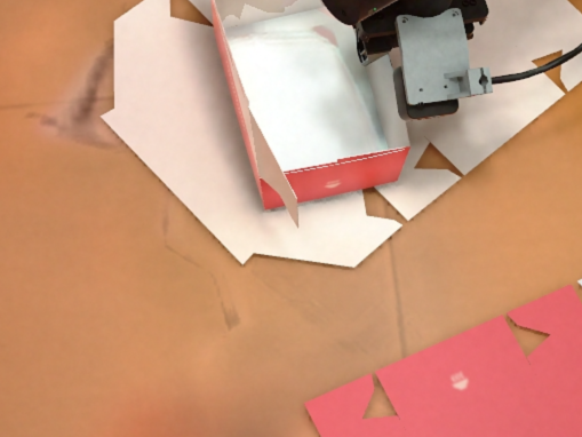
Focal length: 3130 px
The actual distance between pixel [233, 382] and pixel [102, 292] is close to thirteen centimetres.
Pixel [344, 121] appears at a camera distance of two hundred forty-nine centimetres.
From the lens, the open box at [310, 114] is about two hundred forty-nine centimetres away.
The distance from the camera to pixel [53, 212] is two hundred forty-seven centimetres.
In camera coordinates, pixel [364, 145] has a depth of two hundred forty-eight centimetres.
